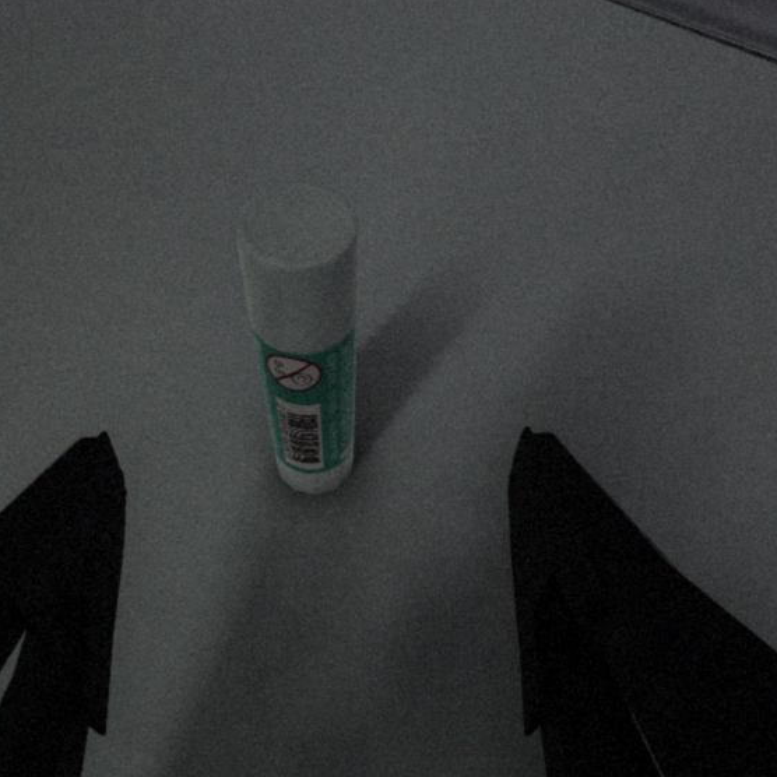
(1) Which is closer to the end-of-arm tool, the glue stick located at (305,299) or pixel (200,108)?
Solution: glue stick located at (305,299)
